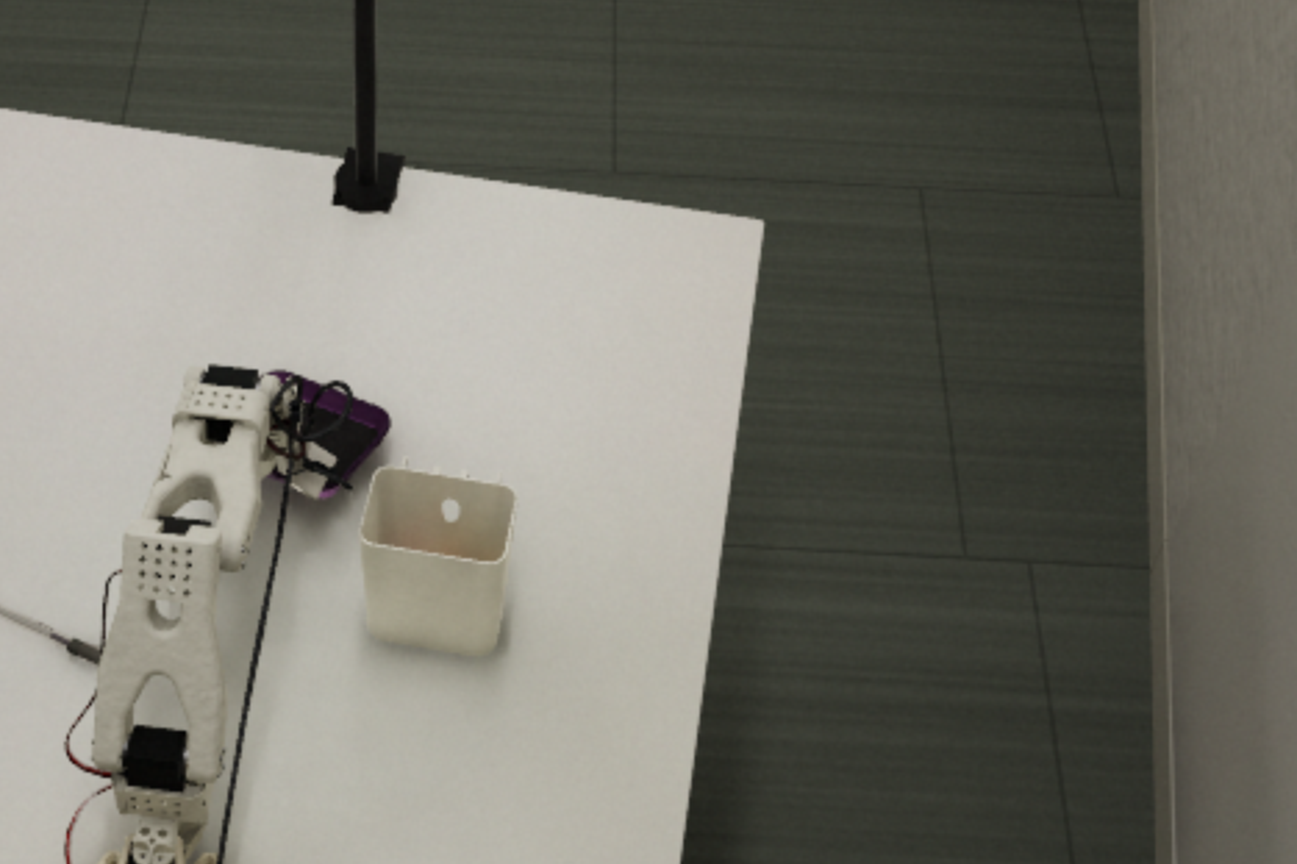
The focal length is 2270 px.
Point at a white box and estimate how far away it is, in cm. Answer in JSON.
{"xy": [437, 559], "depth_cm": 135.4}
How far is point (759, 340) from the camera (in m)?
2.56
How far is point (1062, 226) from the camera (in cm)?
267.9
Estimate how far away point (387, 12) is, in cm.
291.4
